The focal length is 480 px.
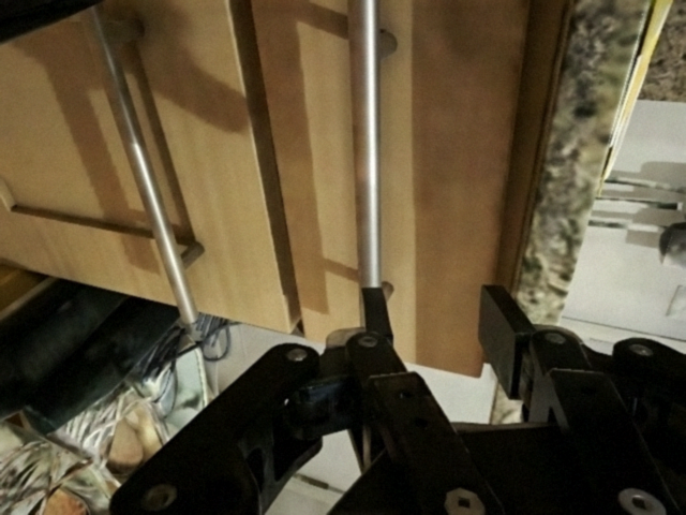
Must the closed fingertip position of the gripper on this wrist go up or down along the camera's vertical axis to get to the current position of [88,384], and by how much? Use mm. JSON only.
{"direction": "down", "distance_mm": 81}

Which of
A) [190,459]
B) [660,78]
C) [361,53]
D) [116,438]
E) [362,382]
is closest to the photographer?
[190,459]

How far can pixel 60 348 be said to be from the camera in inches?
14.61

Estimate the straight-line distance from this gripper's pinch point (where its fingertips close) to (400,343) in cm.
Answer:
11.7

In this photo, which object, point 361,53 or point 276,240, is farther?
point 276,240

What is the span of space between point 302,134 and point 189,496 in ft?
0.60

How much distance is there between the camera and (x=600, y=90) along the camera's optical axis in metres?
0.15

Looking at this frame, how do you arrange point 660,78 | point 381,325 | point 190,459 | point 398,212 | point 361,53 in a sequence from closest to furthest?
point 190,459 < point 381,325 < point 361,53 < point 398,212 < point 660,78

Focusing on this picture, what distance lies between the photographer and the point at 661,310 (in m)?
0.88

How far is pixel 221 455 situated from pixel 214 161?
0.664ft

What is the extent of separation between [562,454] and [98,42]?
9.03 inches

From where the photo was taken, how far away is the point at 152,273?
0.34 m

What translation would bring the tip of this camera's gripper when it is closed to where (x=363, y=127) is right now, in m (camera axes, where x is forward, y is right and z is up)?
(0.013, -0.022, 0.069)

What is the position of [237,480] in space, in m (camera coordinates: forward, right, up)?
(0.080, -0.018, -0.037)

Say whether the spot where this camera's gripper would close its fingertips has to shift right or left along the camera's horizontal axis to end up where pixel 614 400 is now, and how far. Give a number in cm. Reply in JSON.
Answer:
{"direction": "right", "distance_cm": 2.2}

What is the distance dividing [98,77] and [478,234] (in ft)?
0.73

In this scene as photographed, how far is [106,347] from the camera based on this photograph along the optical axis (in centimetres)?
39.9

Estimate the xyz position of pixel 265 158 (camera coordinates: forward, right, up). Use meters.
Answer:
(0.259, -0.041, 0.053)

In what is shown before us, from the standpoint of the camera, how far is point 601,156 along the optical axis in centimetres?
16.1

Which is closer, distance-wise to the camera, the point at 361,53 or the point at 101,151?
the point at 361,53

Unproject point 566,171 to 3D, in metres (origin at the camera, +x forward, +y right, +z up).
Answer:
(0.168, 0.078, 0.030)

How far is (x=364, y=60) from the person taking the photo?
0.17m

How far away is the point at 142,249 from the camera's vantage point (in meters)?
0.33

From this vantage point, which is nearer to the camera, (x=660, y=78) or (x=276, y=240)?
(x=276, y=240)

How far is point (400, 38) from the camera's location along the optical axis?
0.19 m

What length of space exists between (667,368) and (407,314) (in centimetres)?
16.4

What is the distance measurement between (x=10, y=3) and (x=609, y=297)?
1001mm
